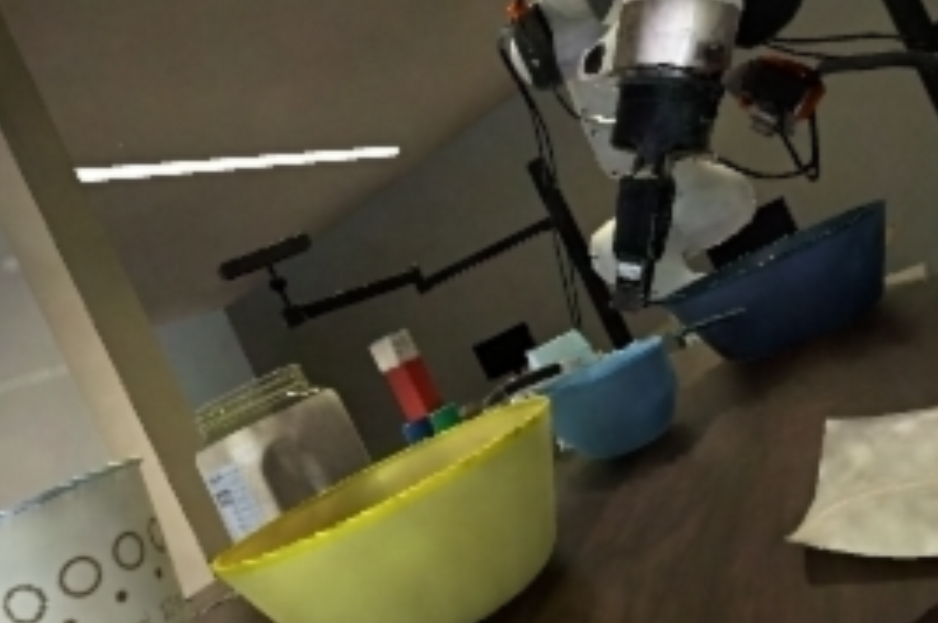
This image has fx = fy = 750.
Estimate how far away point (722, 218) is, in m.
1.099
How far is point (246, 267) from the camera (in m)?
1.303
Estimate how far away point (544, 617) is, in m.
0.282
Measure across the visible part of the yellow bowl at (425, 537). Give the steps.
True size ≈ 13.0 cm
Edges: (273, 621), (552, 481)
Size in pixels = √((552 - 273)² + (621 - 481)²) = 312 px
